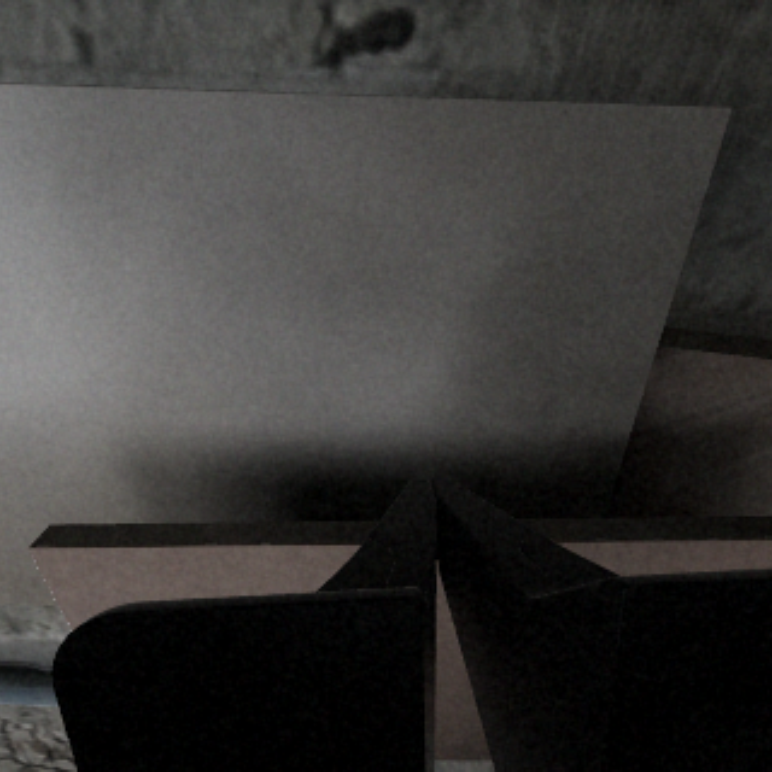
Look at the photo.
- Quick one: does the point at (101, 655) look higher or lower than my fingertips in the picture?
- lower
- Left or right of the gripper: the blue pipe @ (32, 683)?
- left
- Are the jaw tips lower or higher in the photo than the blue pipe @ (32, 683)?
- higher
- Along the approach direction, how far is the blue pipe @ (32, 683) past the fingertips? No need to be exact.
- 4 inches
